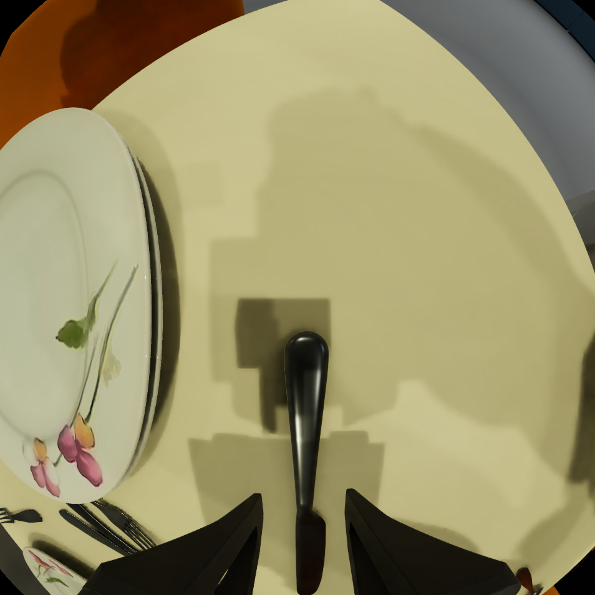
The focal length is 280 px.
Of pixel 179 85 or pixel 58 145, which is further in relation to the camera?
pixel 179 85

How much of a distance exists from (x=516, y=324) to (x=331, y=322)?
11.4 cm

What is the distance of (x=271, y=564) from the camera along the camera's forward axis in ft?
0.43

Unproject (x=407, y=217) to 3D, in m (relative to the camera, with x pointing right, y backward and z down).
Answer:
(0.057, -0.133, -0.042)

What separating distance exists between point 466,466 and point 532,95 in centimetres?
193.2

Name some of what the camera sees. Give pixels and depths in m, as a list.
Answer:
- white floral plate (55, 349): 0.119 m
- steel knife (304, 398): 0.127 m
- steel fork (119, 517): 0.133 m

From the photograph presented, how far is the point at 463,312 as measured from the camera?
0.13 m

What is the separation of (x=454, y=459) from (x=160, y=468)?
0.592ft

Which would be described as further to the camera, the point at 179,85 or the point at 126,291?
the point at 179,85

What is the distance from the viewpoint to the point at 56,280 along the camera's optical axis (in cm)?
11.9

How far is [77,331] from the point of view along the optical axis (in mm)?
119

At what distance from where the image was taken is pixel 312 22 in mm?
137

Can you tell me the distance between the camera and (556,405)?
0.415ft

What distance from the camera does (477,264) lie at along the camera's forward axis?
0.13 metres

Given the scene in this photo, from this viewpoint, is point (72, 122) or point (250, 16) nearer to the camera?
point (72, 122)

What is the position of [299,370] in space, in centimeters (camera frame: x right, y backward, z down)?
(0.1, -12.7, 3.4)

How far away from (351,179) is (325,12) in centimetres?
16.5

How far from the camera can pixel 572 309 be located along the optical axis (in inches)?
5.02
